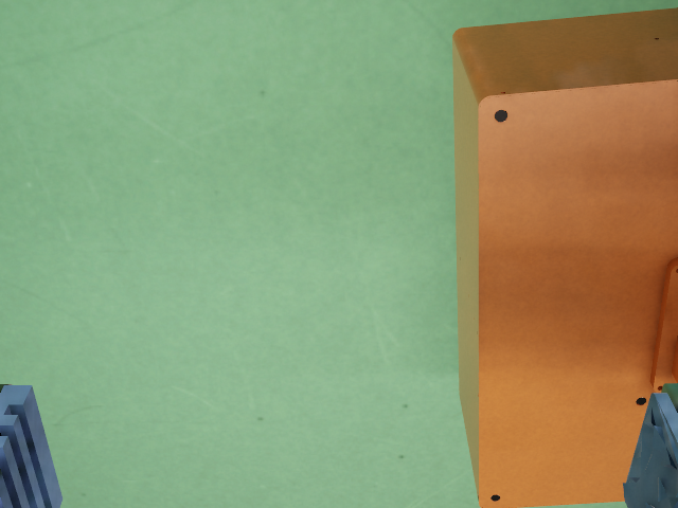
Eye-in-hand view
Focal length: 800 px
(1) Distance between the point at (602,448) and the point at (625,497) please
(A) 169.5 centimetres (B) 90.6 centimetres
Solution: B
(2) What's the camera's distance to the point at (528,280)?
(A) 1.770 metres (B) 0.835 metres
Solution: B
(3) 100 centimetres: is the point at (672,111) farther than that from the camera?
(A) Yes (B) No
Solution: B
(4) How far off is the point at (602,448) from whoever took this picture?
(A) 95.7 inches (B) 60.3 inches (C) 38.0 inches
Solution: C
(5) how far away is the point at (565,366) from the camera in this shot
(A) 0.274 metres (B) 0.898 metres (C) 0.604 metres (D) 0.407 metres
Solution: B
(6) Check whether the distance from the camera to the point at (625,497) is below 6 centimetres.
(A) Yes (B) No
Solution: B
